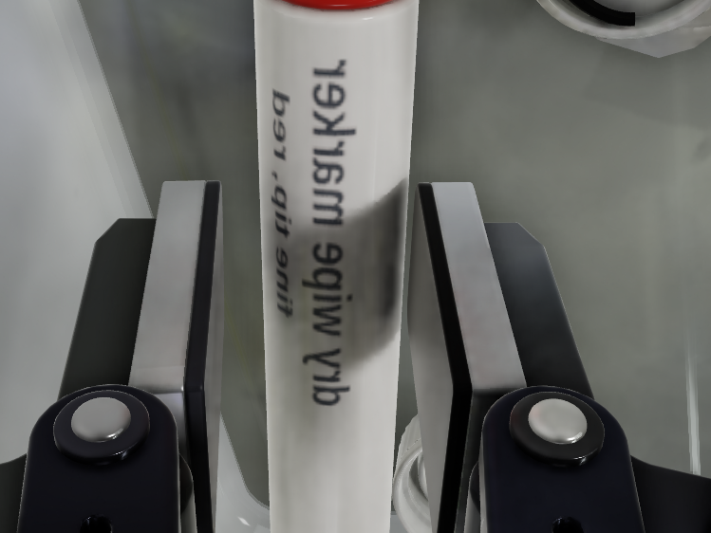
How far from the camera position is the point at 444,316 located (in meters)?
0.11

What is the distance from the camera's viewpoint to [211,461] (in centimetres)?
10.8

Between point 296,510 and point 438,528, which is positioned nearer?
point 438,528

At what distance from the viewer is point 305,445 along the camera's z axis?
0.491 ft

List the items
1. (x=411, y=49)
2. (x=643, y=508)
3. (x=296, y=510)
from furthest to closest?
(x=296, y=510) → (x=411, y=49) → (x=643, y=508)

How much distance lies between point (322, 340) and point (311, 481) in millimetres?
25

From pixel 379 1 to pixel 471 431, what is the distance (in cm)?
4.3

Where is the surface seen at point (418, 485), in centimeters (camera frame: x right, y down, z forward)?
(1.0, 3.4, 17.8)

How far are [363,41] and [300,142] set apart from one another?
0.01 meters

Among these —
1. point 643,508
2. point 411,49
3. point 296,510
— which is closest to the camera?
point 643,508

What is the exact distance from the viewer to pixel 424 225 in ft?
0.40

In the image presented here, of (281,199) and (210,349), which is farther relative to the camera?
(281,199)

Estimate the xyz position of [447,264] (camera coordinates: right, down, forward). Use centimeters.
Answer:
(0.9, 0.0, 11.6)

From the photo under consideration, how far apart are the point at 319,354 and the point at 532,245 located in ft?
0.10

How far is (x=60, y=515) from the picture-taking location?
8.4cm

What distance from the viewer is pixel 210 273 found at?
0.11 m

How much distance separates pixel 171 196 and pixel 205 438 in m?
0.03

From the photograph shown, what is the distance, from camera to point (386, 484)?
0.16 metres

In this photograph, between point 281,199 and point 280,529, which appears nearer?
point 281,199

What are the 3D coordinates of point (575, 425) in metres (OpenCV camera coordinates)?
(0.017, 0.012, 0.092)

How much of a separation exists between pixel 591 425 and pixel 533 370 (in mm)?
16

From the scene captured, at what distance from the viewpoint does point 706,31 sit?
0.12 m

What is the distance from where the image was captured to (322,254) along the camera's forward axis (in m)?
0.13
